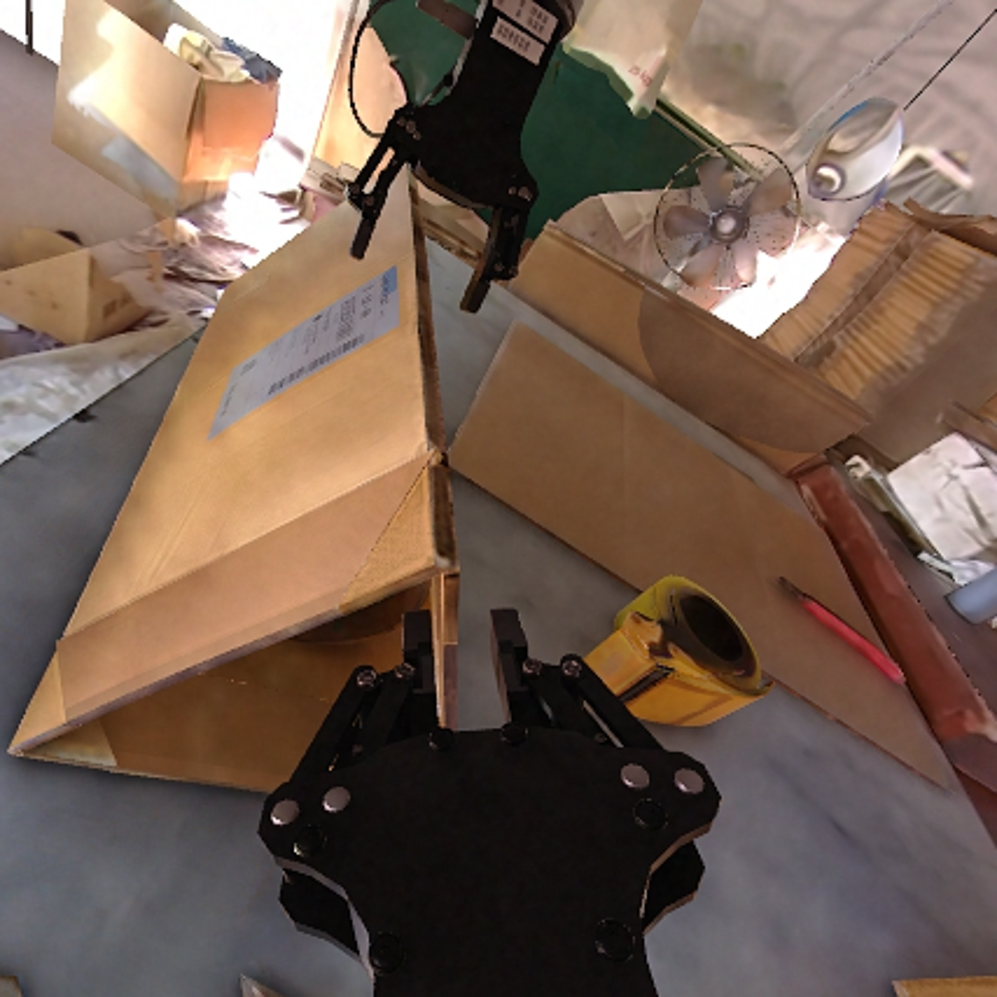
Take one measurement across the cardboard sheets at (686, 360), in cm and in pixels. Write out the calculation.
Real size: about 15.7 cm
Opposite edges: (667, 392), (714, 315)
Size in pixels = sqrt((714 - 667)^2 + (392 - 315)^2) = 90 px
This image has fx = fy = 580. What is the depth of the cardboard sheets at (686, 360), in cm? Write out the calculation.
Distance from the camera = focal length * real size / size in pixels = 580 * 15.7 / 90 = 101.2 cm
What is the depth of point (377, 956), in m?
0.09
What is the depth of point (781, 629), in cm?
67.5
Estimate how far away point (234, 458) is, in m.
0.29
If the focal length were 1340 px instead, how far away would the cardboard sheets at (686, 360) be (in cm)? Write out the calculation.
Distance from the camera = focal length * real size / size in pixels = 1340 * 15.7 / 90 = 233.8 cm
